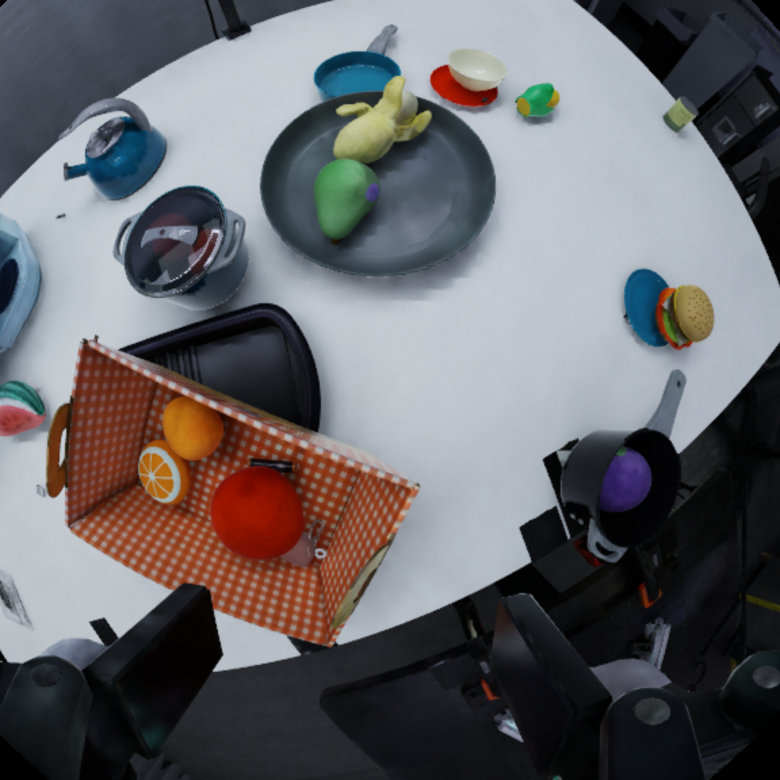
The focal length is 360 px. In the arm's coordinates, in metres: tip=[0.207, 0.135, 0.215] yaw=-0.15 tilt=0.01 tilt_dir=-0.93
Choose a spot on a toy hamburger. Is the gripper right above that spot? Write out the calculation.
Toy hamburger: pixel (684, 324)
Going straight down, the gripper lands at: (369, 472)
Offset right in the picture ≈ 0.350 m
Offset up in the picture ≈ 0.129 m
Picture right, in the arm's axes = (cos(yaw), sin(yaw)) = (cos(-0.15), sin(-0.15)) = (0.989, -0.149)
Picture up, in the arm's axes = (-sin(yaw), cos(yaw)) = (0.149, 0.989)
Move = offset right · picture right + offset up · picture up = 0.350 · (0.989, -0.149) + 0.129 · (0.149, 0.989) = (0.365, 0.075) m
New position = tip + move = (0.207, 0.135) + (0.365, 0.075) = (0.572, 0.210) m
Length of the move = √(0.365² + 0.075²) = 0.373 m
Lined up (within 0.02 m)? 0.373 ≥ 0.02, so no
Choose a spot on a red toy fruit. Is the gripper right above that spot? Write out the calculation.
Red toy fruit: pixel (268, 523)
Going straight down, the gripper lands at: (369, 472)
Offset right in the picture ≈ -0.073 m
Offset up in the picture ≈ -0.040 m
Picture right, in the arm's axes = (cos(yaw), sin(yaw)) = (cos(-0.15), sin(-0.15)) = (0.989, -0.149)
Picture up, in the arm's axes = (-sin(yaw), cos(yaw)) = (0.149, 0.989)
Move = offset right · picture right + offset up · picture up = -0.073 · (0.989, -0.149) + (-0.040) · (0.149, 0.989) = (-0.078, -0.029) m
New position = tip + move = (0.207, 0.135) + (-0.078, -0.029) = (0.129, 0.106) m
Length of the move = √((-0.078)² + (-0.029)²) = 0.083 m
Lined up (within 0.02 m)? 0.083 ≥ 0.02, so no
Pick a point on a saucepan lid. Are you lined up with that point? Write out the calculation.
Saucepan lid: pixel (155, 248)
Going straight down, the gripper lands at: (369, 472)
Offset right in the picture ≈ -0.197 m
Offset up in the picture ≈ 0.183 m
Picture right, in the arm's axes = (cos(yaw), sin(yaw)) = (cos(-0.15), sin(-0.15)) = (0.989, -0.149)
Picture up, in the arm's axes = (-sin(yaw), cos(yaw)) = (0.149, 0.989)
Move = offset right · picture right + offset up · picture up = -0.197 · (0.989, -0.149) + 0.183 · (0.149, 0.989) = (-0.168, 0.210) m
New position = tip + move = (0.207, 0.135) + (-0.168, 0.210) = (0.039, 0.345) m
Length of the move = √((-0.168)² + 0.210²) = 0.269 m
Lined up (within 0.02 m)? 0.269 ≥ 0.02, so no
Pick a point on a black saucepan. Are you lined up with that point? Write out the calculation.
Black saucepan: pixel (574, 481)
Going straight down, the gripper lands at: (369, 472)
Offset right in the picture ≈ 0.195 m
Offset up in the picture ≈ -0.029 m
Picture right, in the arm's axes = (cos(yaw), sin(yaw)) = (cos(-0.15), sin(-0.15)) = (0.989, -0.149)
Picture up, in the arm's axes = (-sin(yaw), cos(yaw)) = (0.149, 0.989)
Move = offset right · picture right + offset up · picture up = 0.195 · (0.989, -0.149) + (-0.029) · (0.149, 0.989) = (0.189, -0.058) m
New position = tip + move = (0.207, 0.135) + (0.189, -0.058) = (0.396, 0.077) m
Length of the move = √(0.189² + (-0.058)²) = 0.198 m
Lined up (within 0.02 m)? 0.198 ≥ 0.02, so no
